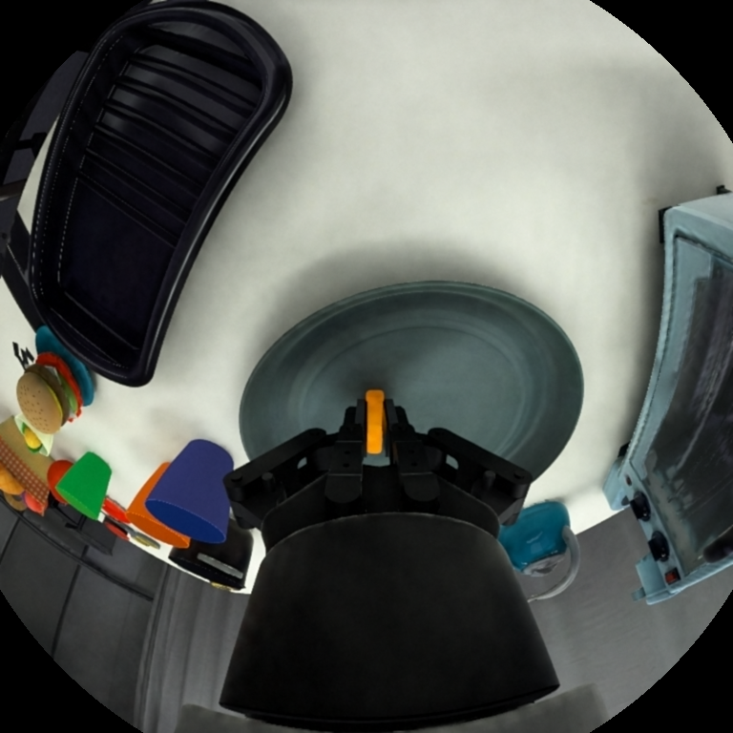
The black baking tray located at <101, 198> appears at a camera distance of twelve centimetres.
Along the camera's viewing axis, the point at <460, 93> is ten centimetres out.
The depth at the teal container located at <535, 534> is thirty centimetres.
The green cup located at <81, 487> is at a depth of twenty-three centimetres.
The direct distance between the teal container located at <535, 534> and the toy hamburger located at <42, 397> works out to fifty-seven centimetres.
The z-distance from the camera to the toy hamburger located at <42, 397> is fifteen centimetres.
Of the two, the blue cup located at <182, 492> and the point at <148, 408>, the one nearest the camera is the blue cup located at <182, 492>.
Straight-line distance, the green cup located at <81, 487> to the blue cup located at <182, 492>: twenty-four centimetres.
